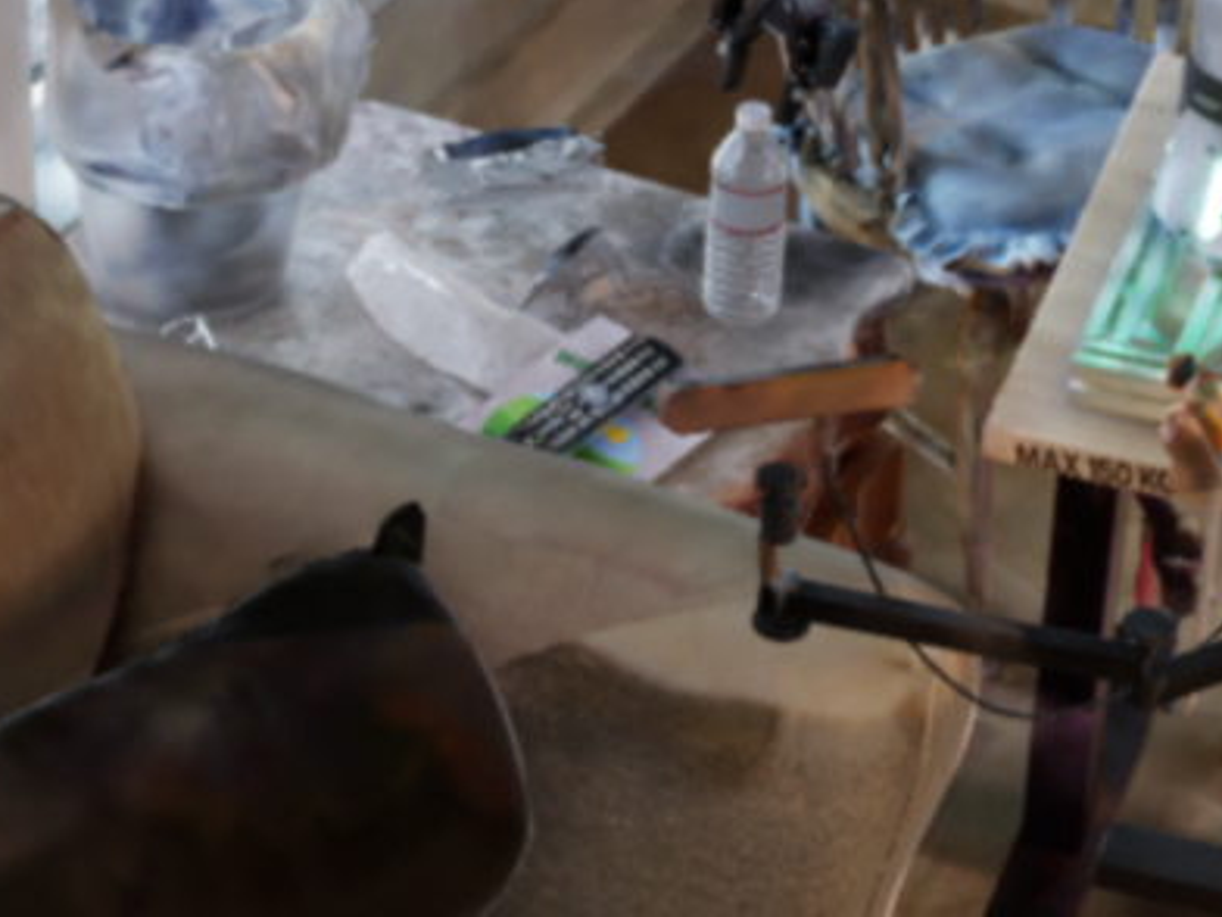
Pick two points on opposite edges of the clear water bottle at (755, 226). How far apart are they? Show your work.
Real size: about 6.3 cm
Endpoints: (708, 223), (785, 228)
Size in pixels = sqrt((785 - 708)^2 + (228 - 223)^2) = 77 px
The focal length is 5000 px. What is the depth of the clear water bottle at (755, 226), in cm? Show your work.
Distance = focal length * real size / size in pixels = 5000 * 6.3 / 77 = 409.1 cm
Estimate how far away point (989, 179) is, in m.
4.546
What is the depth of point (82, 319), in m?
3.644
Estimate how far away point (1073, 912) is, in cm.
419.0
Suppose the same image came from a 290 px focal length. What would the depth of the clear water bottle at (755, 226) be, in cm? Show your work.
Distance = focal length * real size / size in pixels = 290 * 6.3 / 77 = 23.7 cm
